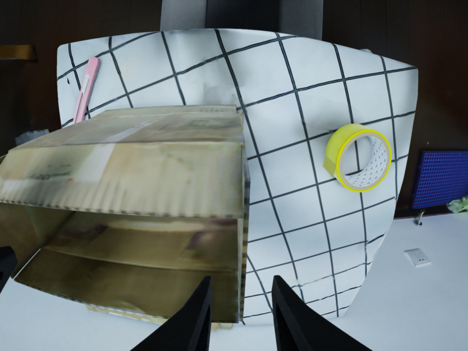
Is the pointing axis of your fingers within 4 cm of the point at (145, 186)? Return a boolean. False
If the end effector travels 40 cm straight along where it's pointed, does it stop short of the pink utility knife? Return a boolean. False
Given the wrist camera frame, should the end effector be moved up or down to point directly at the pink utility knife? up
